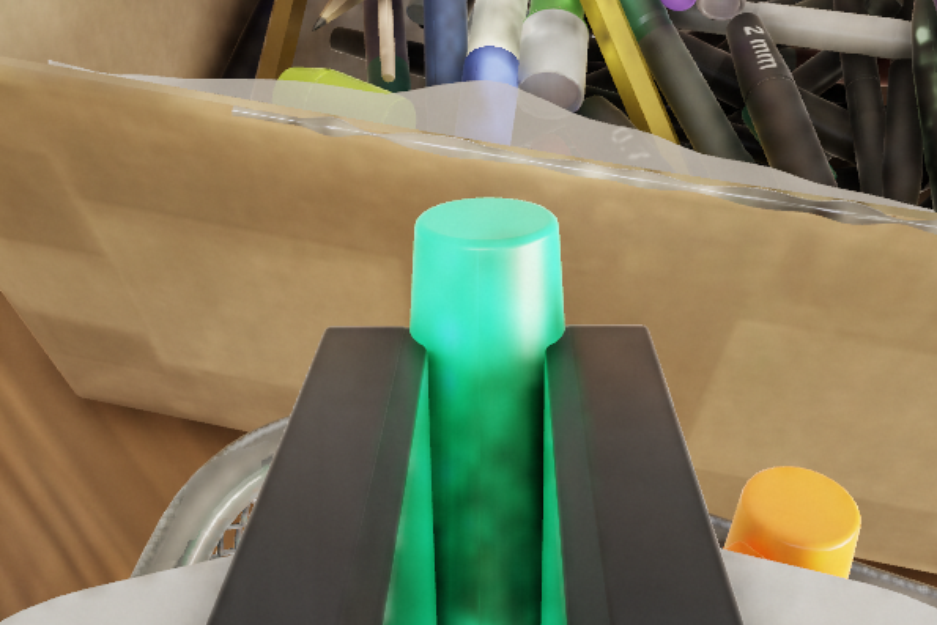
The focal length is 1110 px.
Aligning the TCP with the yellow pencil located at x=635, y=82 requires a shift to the right.
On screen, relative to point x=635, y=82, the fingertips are lower.
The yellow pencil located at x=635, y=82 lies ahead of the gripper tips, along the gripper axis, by 154 mm.
